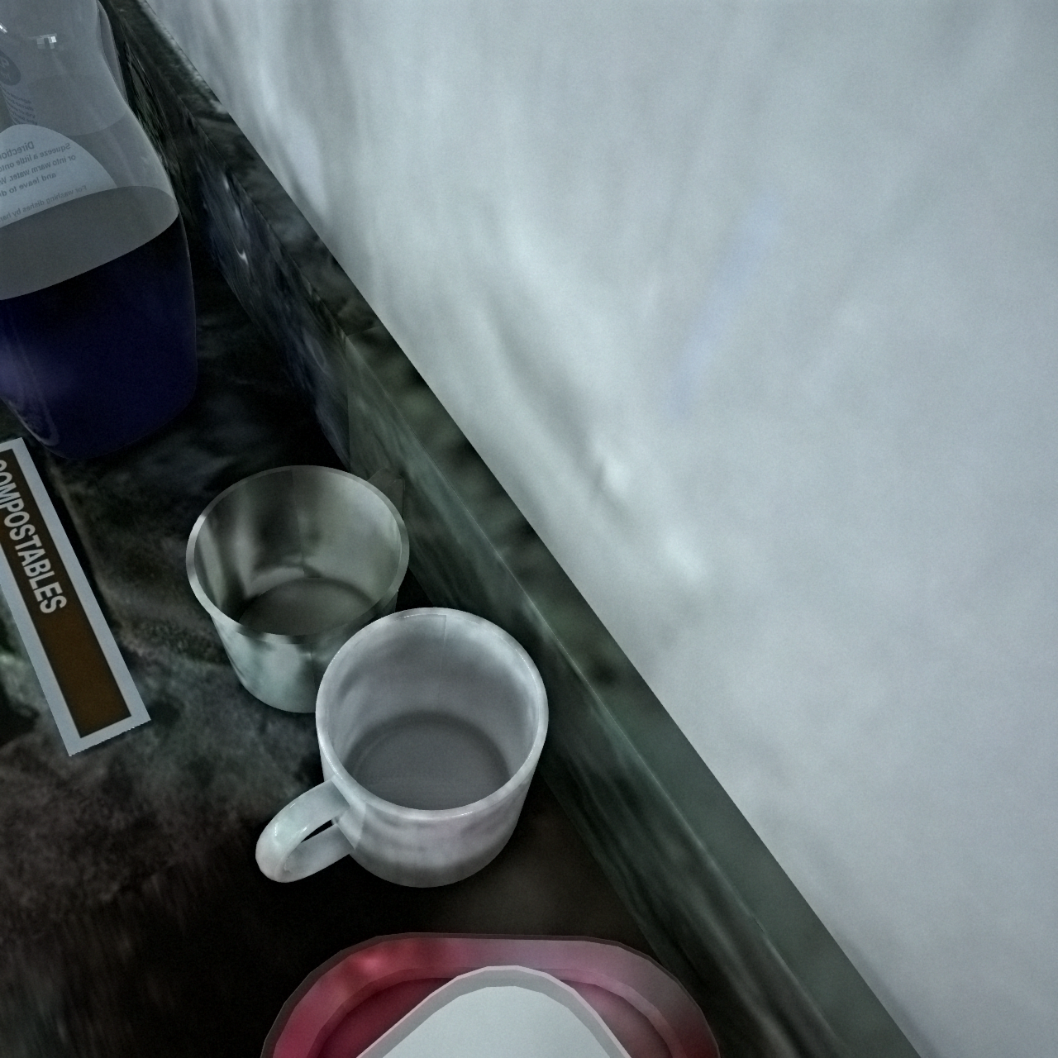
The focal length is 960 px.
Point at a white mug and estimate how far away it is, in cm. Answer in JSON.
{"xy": [451, 706], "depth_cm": 41.5}
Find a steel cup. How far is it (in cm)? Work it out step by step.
Position in the image: (346, 555)
Edge pixels: (297, 465), (297, 712)
Size in pixels = 712 - 465 = 247 px
Actual size ≈ 10.6 cm
Distance from the camera = focal length · actual size / size in pixels = 960 · 10.6 / 247 = 41.2 cm
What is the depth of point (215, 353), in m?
0.55
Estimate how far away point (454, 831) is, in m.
0.32
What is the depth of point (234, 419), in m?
0.52
